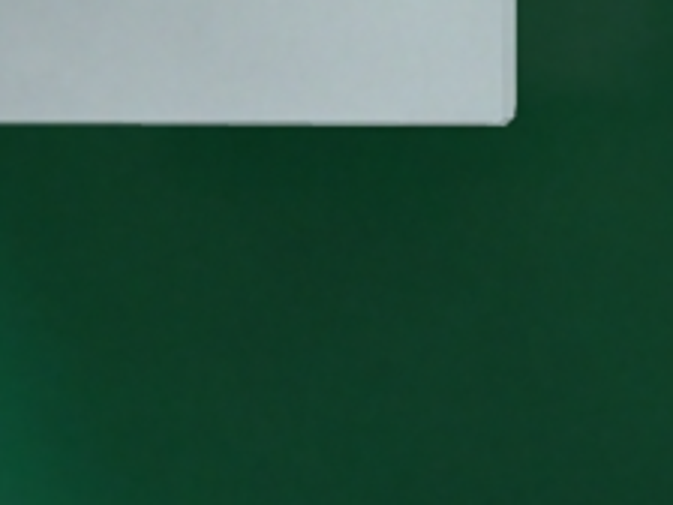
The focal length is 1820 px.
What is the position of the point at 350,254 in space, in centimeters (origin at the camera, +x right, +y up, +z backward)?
(0.2, 0.0, -25.4)

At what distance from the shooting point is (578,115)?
0.796ft

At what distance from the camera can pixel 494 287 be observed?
0.248 meters

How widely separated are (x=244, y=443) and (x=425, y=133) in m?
0.052

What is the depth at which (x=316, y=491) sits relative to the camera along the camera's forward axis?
0.848 feet

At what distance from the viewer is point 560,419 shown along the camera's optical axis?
0.813ft

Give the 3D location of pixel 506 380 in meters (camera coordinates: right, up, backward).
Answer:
(0.023, -0.017, -0.249)

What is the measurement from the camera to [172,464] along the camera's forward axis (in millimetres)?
264

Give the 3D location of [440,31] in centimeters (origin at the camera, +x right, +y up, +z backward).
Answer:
(1.0, 2.1, -17.4)

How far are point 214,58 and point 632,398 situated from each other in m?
0.093

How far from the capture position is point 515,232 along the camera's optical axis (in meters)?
0.247

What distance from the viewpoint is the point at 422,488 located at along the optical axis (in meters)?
0.254

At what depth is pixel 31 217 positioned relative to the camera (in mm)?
266

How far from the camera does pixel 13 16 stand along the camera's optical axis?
17.9cm

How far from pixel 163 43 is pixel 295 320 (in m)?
0.085
